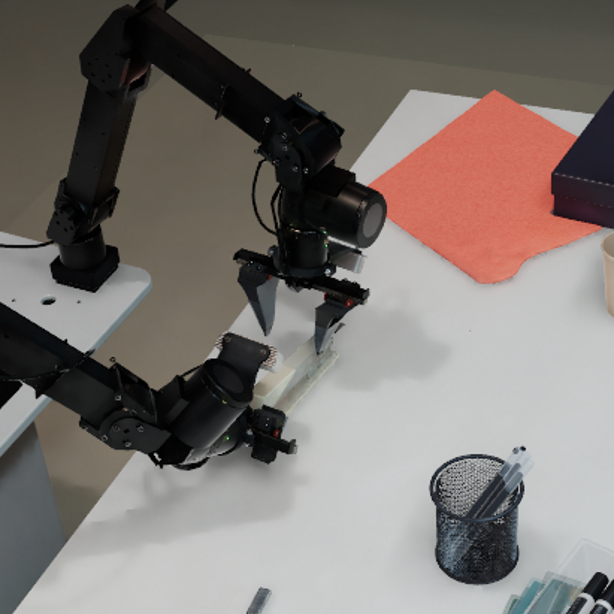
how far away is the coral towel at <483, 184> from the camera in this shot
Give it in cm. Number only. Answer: 188
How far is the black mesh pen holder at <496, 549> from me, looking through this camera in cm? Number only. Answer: 130
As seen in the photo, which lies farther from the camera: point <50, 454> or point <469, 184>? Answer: point <50, 454>
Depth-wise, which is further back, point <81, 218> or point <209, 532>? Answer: point <81, 218>
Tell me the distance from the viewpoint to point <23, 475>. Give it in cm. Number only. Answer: 191
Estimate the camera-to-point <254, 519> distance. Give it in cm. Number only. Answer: 142
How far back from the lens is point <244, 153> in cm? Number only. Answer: 348
